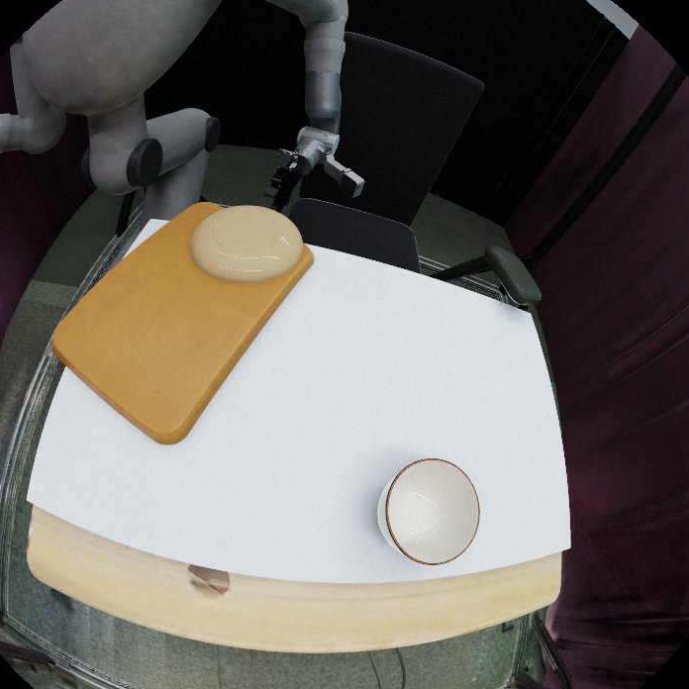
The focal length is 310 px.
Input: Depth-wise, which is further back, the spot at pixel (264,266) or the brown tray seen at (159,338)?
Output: The spot at pixel (264,266)
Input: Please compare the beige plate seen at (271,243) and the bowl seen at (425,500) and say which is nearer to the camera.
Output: The bowl
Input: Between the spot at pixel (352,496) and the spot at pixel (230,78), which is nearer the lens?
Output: The spot at pixel (352,496)
